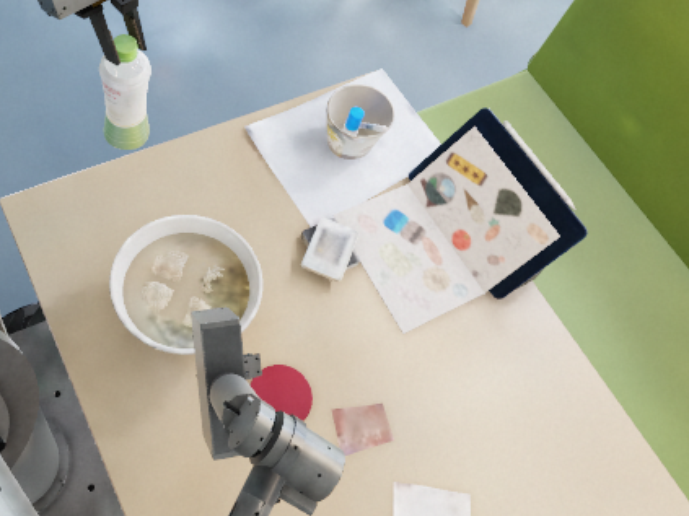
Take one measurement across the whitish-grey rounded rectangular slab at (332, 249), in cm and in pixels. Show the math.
True size ~ 6.5 cm
Opposite edges: (311, 241), (350, 257)
Size in the image = sqrt((350 - 311)**2 + (257 - 241)**2) = 42 px
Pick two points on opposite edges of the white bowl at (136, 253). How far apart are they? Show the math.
True size ~ 21.0 cm
Opposite edges: (115, 313), (253, 251)
Size in the image = sqrt((253 - 115)**2 + (313 - 251)**2) = 151 px
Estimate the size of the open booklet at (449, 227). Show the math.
True size ~ 27.3 cm
Opposite edges: (369, 278), (519, 184)
Size in the image = sqrt((519 - 369)**2 + (278 - 184)**2) = 177 px
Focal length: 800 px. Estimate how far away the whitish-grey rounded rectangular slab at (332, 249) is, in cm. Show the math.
Distance = focal length * true size / size in the image = 800 * 6.5 / 42 = 123.8 cm
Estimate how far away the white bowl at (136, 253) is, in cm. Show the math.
Distance = focal length * true size / size in the image = 800 * 21.0 / 151 = 111.3 cm
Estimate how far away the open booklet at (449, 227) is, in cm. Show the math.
Distance = focal length * true size / size in the image = 800 * 27.3 / 177 = 123.4 cm
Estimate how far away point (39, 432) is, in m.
1.213
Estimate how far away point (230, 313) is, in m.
0.898
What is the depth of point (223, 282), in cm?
113.2
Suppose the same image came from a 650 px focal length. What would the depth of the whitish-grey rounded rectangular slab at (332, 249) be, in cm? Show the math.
Distance = focal length * true size / size in the image = 650 * 6.5 / 42 = 100.6 cm
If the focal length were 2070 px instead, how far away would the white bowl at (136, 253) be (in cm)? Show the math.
Distance = focal length * true size / size in the image = 2070 * 21.0 / 151 = 287.9 cm
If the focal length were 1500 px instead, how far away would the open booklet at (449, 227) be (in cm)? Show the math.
Distance = focal length * true size / size in the image = 1500 * 27.3 / 177 = 231.4 cm
